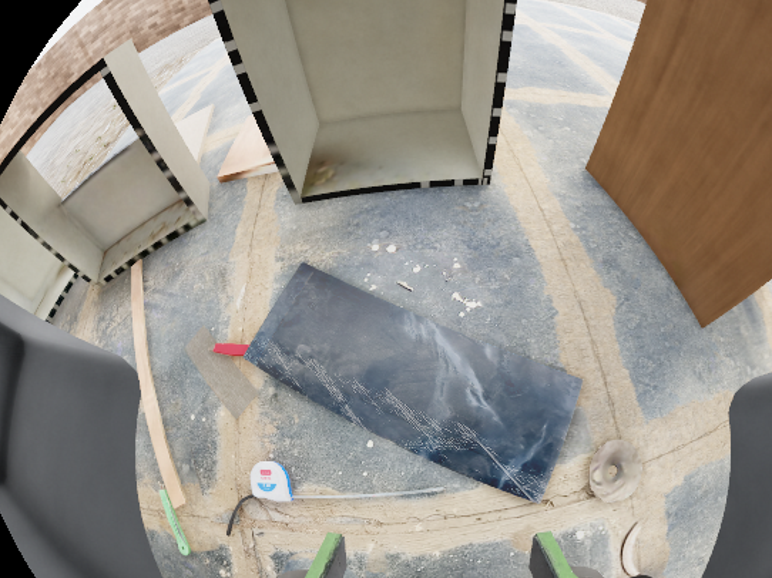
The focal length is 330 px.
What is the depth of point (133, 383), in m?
0.011
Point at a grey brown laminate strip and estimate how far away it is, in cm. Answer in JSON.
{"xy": [230, 395], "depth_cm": 47.3}
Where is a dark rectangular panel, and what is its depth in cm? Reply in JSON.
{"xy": [348, 365], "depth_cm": 49.3}
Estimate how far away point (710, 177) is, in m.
0.381
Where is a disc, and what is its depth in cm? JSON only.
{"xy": [630, 471], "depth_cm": 40.8}
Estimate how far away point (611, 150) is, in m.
0.580
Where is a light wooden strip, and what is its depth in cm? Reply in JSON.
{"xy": [168, 470], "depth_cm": 40.5}
